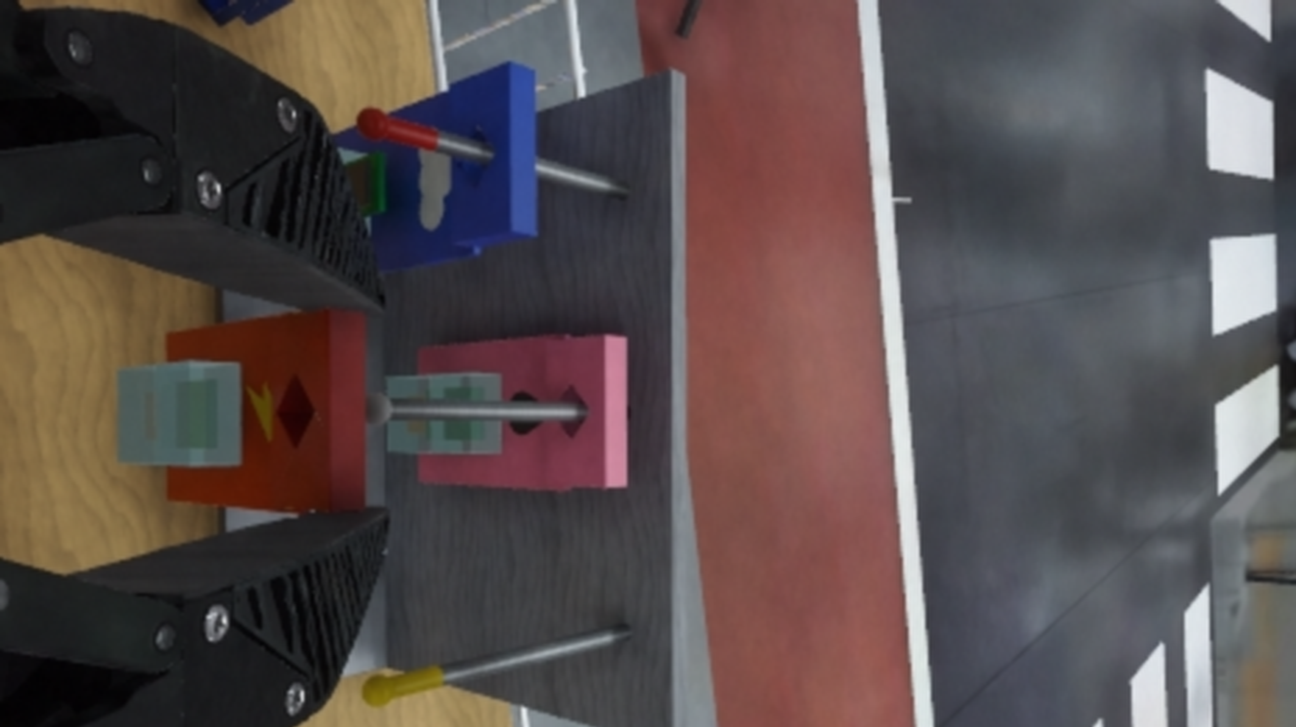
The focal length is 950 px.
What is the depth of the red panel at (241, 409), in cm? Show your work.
True span: about 4.4 cm
Endpoints: (241, 321), (241, 509)
Span in the image = 509 - 321 = 188 px
Distance = focal length * true span / span in the image = 950 * 4.4 / 188 = 22.2 cm
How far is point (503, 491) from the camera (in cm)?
30.3
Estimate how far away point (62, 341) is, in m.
0.274
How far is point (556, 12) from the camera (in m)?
1.634
